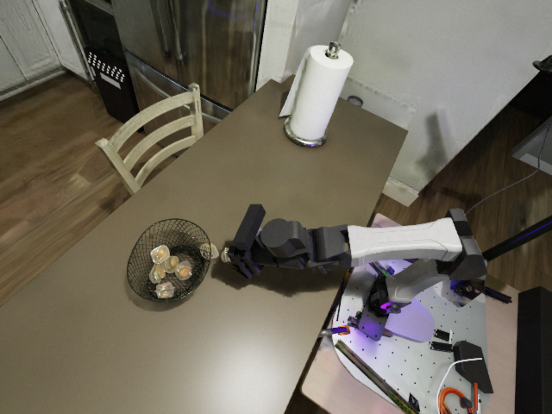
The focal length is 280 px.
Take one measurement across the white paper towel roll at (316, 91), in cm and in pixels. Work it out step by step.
Real size ≈ 16.7 cm
Endpoints: (293, 82), (337, 100)
Size in the image = √((337 - 293)² + (100 - 82)²) = 48 px
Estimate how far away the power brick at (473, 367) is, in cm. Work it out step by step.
Real size ≈ 8.4 cm
Endpoints: (457, 372), (485, 364)
Size in the image = √((485 - 457)² + (372 - 364)²) = 29 px
Depth = focal length × real size / size in the image = 280 × 8.4 / 29 = 81.1 cm
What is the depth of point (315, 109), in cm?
95.2
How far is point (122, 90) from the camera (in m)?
1.896
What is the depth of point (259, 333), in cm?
68.4
